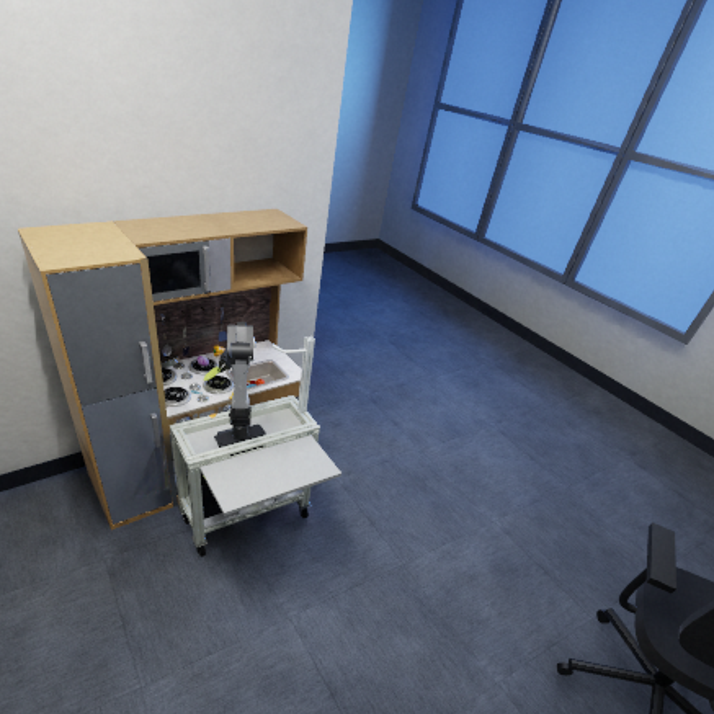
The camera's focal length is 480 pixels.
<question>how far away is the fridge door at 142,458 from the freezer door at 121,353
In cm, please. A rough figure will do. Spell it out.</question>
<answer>fifty-two centimetres</answer>
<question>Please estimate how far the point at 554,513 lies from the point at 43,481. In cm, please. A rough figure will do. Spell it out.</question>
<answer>two hundred sixty-six centimetres</answer>
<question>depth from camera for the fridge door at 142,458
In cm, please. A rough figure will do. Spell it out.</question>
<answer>one hundred ninety-three centimetres</answer>
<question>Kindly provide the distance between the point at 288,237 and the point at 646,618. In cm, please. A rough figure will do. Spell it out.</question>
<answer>one hundred ninety-eight centimetres</answer>
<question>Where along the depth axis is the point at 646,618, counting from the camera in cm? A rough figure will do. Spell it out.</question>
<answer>one hundred fifty-six centimetres</answer>
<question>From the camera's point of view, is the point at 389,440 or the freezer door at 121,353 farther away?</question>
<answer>the point at 389,440</answer>
